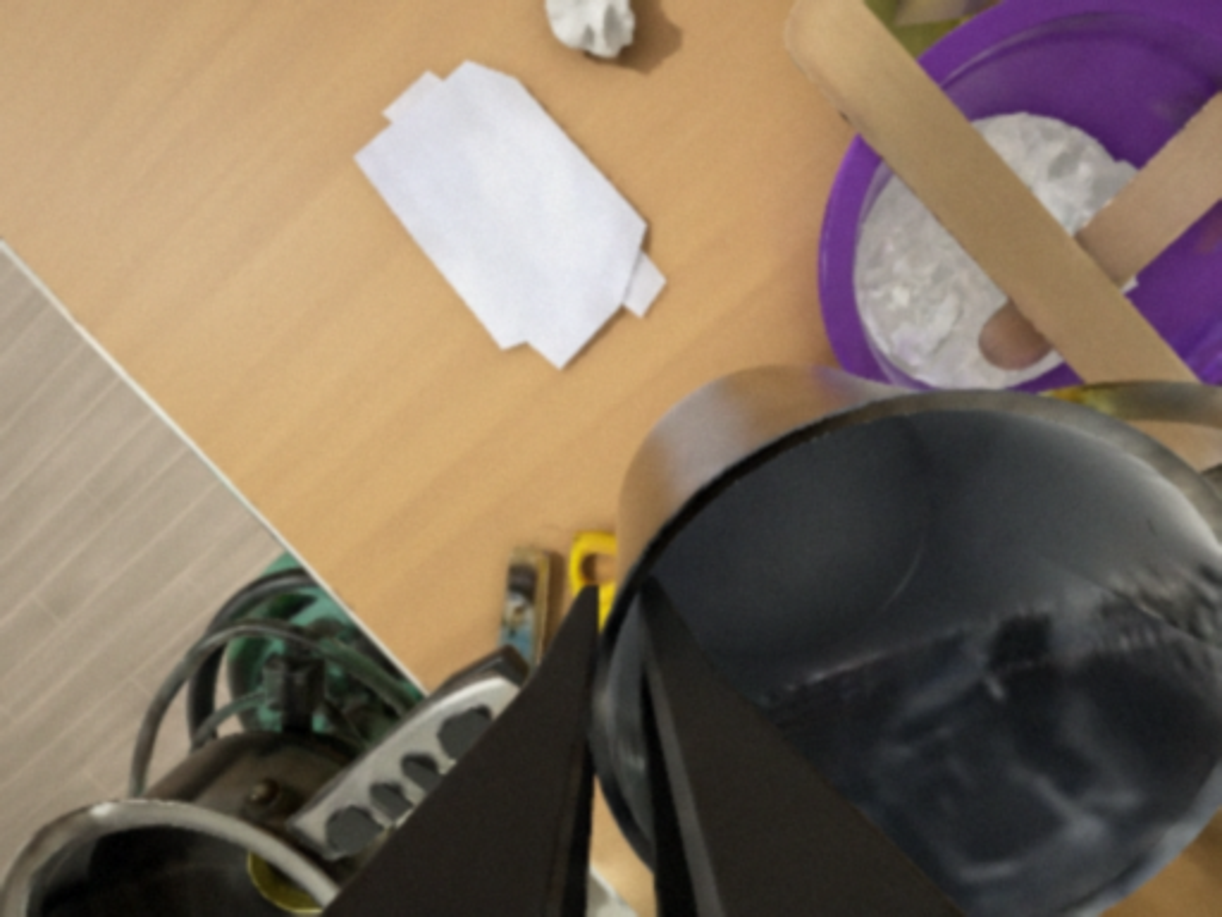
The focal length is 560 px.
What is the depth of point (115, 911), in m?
0.345
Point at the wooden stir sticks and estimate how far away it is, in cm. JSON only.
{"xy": [943, 156], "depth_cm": 18.1}
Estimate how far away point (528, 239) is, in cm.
25.0
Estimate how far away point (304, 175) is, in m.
0.255
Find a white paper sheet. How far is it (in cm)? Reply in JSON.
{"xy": [511, 177], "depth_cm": 24.5}
